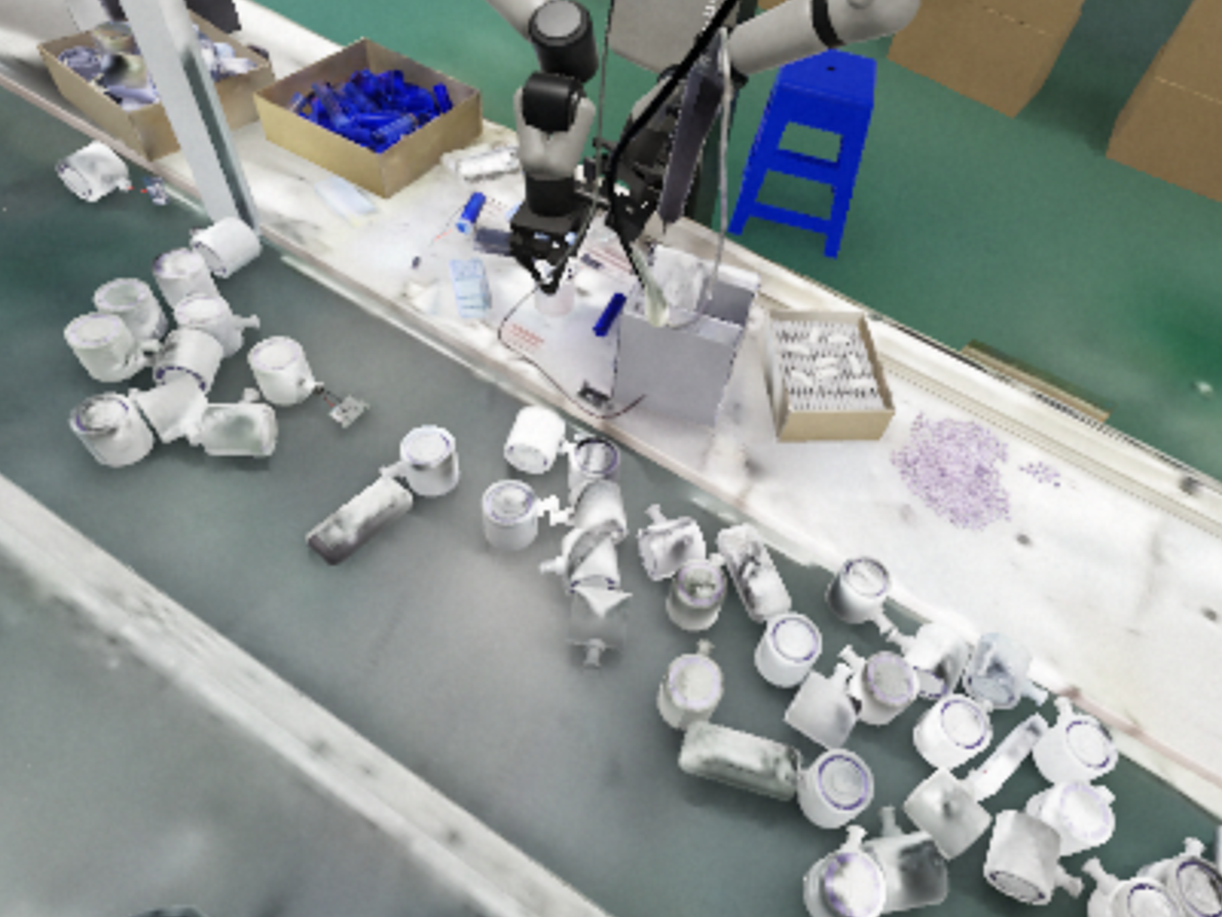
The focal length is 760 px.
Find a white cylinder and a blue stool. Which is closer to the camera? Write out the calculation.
White cylinder: pixel (844, 790), depth: about 64.3 cm
Blue stool: pixel (844, 108), depth: about 193.9 cm
Comparison: 64.3 < 193.9
Answer: white cylinder
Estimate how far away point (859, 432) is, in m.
0.904
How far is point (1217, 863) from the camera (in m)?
0.676
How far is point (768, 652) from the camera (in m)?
0.714
